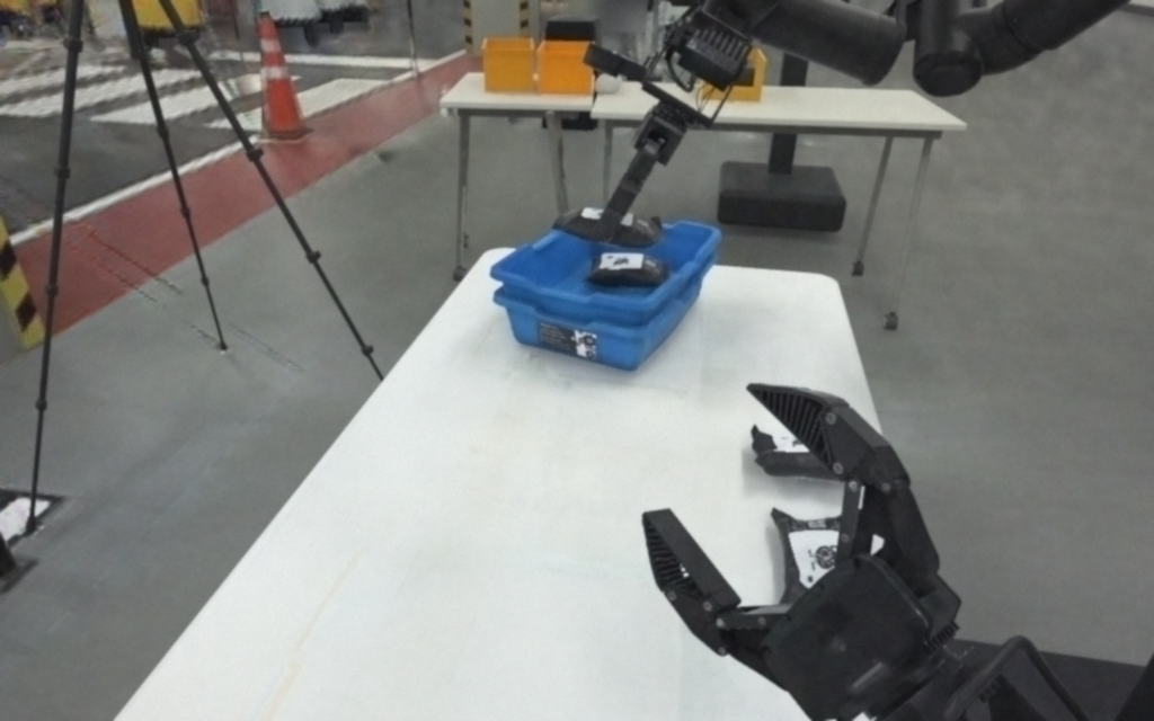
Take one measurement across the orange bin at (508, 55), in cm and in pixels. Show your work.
Real size ≈ 17.8 cm
Edges: (483, 64), (533, 64)
Size in pixels = 533 - 483 = 50 px
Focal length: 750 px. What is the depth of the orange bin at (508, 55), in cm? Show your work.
Depth = focal length · real size / size in pixels = 750 · 17.8 / 50 = 267.0 cm
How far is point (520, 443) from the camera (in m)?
0.858
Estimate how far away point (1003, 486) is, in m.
2.003
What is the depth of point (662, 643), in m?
0.618
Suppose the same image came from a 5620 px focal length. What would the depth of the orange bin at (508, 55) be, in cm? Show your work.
Depth = focal length · real size / size in pixels = 5620 · 17.8 / 50 = 2000.7 cm
